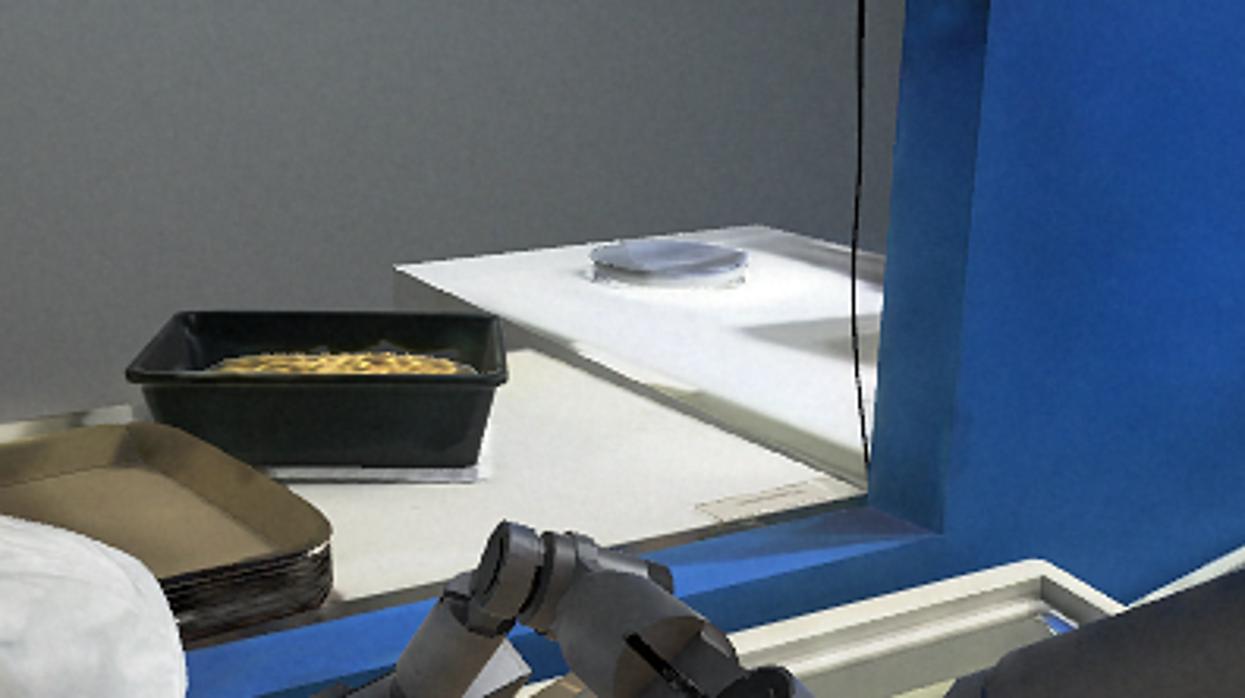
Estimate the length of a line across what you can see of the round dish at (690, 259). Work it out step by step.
Actual span ~ 23.4 cm
Edge pixels: (594, 264), (748, 264)
Span in the image = 748 - 594 = 154 px
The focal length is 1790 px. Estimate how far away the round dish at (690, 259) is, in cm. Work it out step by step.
Distance = focal length * actual span / span in the image = 1790 * 23.4 / 154 = 272.0 cm
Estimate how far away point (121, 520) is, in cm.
157.3
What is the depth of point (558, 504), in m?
1.733
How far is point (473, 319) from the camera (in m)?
2.042
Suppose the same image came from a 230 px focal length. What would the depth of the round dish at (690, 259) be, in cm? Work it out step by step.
Distance = focal length * actual span / span in the image = 230 * 23.4 / 154 = 34.9 cm
